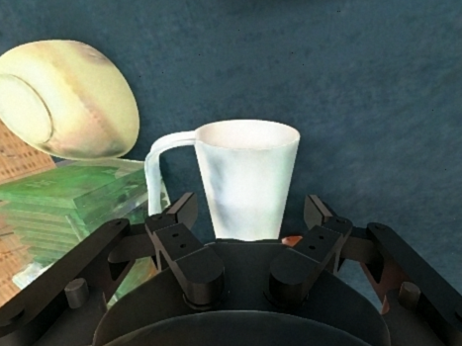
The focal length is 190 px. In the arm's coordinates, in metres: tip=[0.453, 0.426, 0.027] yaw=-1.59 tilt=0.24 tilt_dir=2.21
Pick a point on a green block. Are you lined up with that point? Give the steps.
Green block: pixel (46, 185)
Going straight down, the gripper lands at: (260, 178)
Gap right in the image ≈ -0.171 m
Gap up in the image ≈ 0.007 m, after correcting for the viewing angle (in raw pixels, the point is below the landing spot)
Image right, in the arm's axes = (cos(yaw), sin(yaw)) = (cos(-1.59), sin(-1.59)) = (-0.019, -1.000)
Image up, in the arm's axes = (-sin(yaw), cos(yaw)) = (1.000, -0.019)
Move = gap right × image right + gap up × image up = -0.171 × (-0.019, -1.000) + 0.007 × (1.000, -0.019) = (0.010, 0.171) m
Target = tip + move = (0.453, 0.426) + (0.010, 0.171) = (0.463, 0.597) m
Length of the move = √(0.010² + 0.171²) = 0.171 m
Lined up (within 0.02 m)? 0.171 ≥ 0.02, so no
